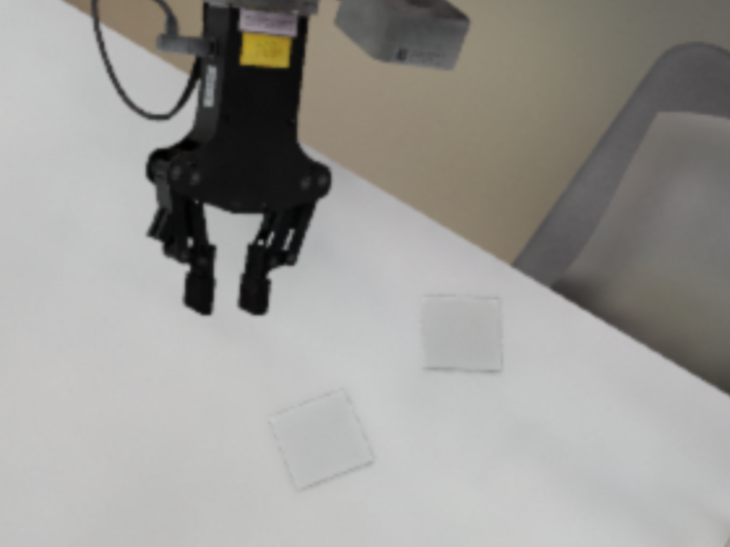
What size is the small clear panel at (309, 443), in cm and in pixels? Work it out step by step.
Real size ≈ 4.9 cm
Endpoints: (281, 455), (359, 423)
Apparent size = √((359 - 281)² + (455 - 423)²) = 84 px
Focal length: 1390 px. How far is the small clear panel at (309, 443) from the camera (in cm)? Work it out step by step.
Distance = focal length · real size / apparent size = 1390 · 4.9 / 84 = 81.1 cm
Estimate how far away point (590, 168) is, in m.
1.483
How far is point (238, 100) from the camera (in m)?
0.662
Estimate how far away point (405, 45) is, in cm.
54.9
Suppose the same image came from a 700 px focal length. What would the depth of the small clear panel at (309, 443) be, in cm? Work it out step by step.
Distance = focal length · real size / apparent size = 700 · 4.9 / 84 = 40.8 cm
